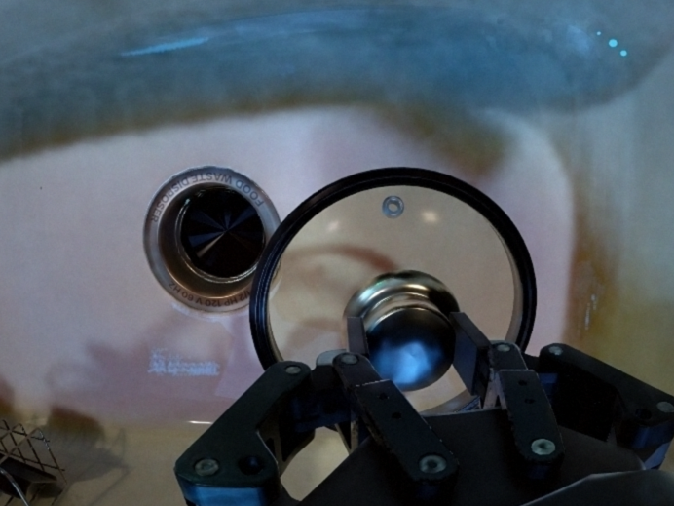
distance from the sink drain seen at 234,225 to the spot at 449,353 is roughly 234 mm
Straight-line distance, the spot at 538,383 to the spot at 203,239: 302 mm.
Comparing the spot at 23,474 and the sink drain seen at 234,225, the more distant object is the sink drain seen at 234,225.
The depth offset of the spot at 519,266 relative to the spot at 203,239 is -147 mm.
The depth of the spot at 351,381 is 108 mm.
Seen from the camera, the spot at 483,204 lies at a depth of 177 mm.
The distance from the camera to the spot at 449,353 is 156 mm.
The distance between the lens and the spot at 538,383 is 91 mm.
